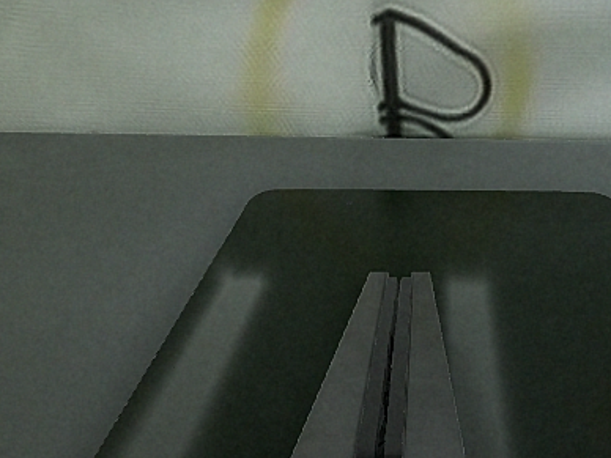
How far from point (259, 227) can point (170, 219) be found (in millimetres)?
40

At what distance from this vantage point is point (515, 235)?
0.137 metres

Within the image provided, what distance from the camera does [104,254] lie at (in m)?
0.171

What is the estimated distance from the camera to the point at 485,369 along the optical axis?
0.326 feet

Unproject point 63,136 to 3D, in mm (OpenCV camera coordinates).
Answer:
(-114, -47, 263)

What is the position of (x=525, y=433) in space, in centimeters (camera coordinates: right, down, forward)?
(4.4, 4.1, 8.6)

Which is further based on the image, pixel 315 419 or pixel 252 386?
pixel 252 386

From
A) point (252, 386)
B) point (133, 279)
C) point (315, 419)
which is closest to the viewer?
point (315, 419)

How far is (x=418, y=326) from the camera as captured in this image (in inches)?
2.93

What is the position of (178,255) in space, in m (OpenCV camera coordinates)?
(-0.038, 0.008, 0.165)

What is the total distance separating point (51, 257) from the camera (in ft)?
0.570

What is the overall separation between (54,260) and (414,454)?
0.152 meters

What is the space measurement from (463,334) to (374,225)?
54 millimetres

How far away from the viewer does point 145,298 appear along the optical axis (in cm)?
14.9

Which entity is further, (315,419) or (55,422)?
(55,422)

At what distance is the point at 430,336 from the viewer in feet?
0.233

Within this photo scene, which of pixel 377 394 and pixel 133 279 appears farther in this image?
pixel 133 279

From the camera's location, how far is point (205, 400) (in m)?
0.108

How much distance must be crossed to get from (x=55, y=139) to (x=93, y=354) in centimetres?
16.1

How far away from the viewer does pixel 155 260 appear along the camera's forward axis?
0.164 metres

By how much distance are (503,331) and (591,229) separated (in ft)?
0.189

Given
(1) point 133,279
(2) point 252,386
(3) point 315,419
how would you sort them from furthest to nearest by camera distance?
1. (1) point 133,279
2. (2) point 252,386
3. (3) point 315,419

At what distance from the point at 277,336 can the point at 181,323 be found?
0.026 m
